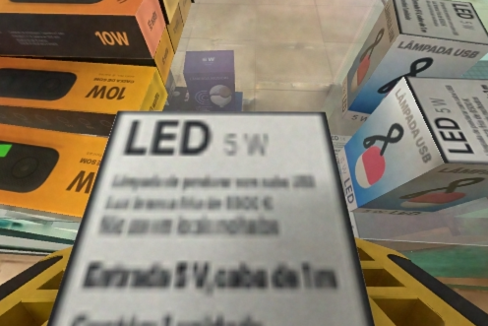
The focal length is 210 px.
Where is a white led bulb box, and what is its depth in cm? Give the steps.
Pixel: (248, 257)
Edge pixels: (70, 250), (357, 250)
Apparent span = 357 - 70 = 287 px
Physical span ≈ 5.9 cm
Depth = focal length × physical span / apparent span = 210 × 5.9 / 287 = 4.3 cm
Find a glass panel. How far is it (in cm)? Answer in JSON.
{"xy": [19, 249], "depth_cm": 25.4}
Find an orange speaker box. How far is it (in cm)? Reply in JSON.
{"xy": [124, 12], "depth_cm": 18.4}
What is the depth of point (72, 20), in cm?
18.8
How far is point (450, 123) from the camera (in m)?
0.107
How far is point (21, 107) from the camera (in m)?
0.190
